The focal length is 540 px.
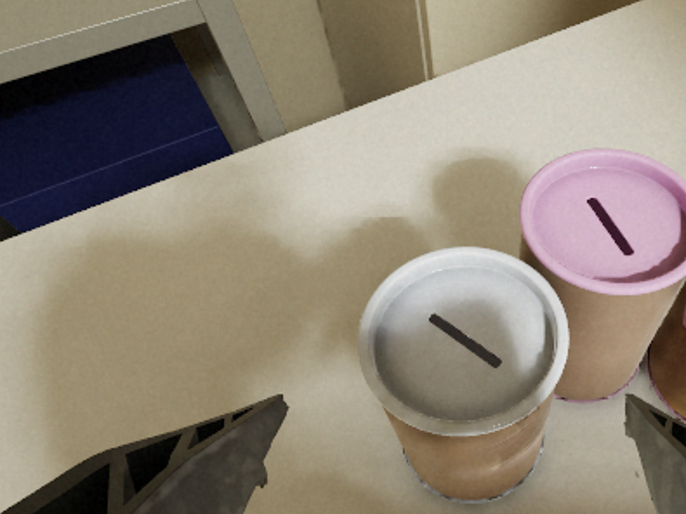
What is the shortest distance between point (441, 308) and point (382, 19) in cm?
66.1

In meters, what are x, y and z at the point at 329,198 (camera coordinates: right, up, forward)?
(0.003, 0.037, 0.377)

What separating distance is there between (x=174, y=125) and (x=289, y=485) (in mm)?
569

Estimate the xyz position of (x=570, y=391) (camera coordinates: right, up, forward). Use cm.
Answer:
(11.7, -6.8, 24.2)

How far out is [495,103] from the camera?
0.40 meters

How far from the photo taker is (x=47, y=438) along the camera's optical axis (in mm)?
320

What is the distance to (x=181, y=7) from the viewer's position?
590 mm

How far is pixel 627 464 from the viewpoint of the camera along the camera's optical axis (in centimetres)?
22.6

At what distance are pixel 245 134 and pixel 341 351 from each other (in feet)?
2.35

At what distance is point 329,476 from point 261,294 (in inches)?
4.70

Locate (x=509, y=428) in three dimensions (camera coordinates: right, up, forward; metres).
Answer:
(0.057, -0.056, 0.162)

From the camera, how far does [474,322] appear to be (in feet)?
0.61

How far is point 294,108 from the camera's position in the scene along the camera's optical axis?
123.5cm

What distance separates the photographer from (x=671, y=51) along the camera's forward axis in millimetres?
394

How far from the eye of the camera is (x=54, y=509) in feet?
0.31

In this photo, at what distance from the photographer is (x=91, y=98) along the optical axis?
0.81m
